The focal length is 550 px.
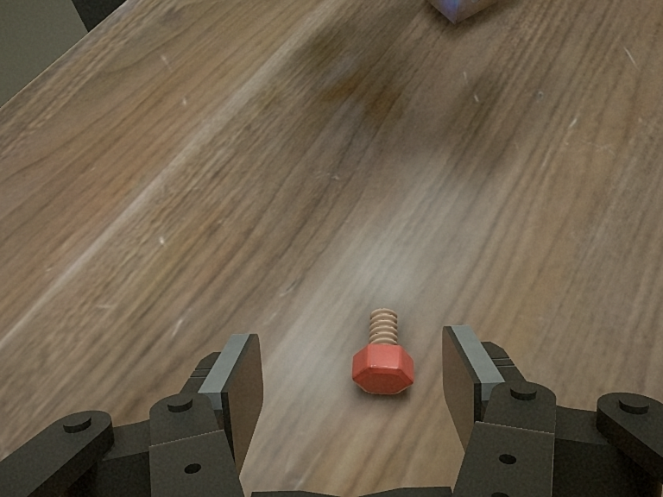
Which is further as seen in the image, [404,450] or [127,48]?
[127,48]

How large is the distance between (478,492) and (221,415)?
62mm

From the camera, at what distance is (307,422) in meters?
0.23

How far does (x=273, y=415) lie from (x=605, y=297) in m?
0.16

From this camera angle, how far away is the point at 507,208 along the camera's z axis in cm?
27.4

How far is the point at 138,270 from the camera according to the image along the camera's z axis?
10.33 inches

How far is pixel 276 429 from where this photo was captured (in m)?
0.23

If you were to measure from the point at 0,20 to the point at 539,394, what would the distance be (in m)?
1.94

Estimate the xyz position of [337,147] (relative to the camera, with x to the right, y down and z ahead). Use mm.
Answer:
(3, -54, 293)

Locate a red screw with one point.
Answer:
(385, 361)

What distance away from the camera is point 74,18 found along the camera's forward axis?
1608 mm

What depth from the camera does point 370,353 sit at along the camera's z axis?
21.8cm

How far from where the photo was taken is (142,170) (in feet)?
0.95

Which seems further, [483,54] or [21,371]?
[483,54]

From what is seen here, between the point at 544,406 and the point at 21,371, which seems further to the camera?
the point at 21,371

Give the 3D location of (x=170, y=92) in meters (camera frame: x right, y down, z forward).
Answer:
(-0.092, -0.089, 0.313)

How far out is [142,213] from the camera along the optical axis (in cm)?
27.7
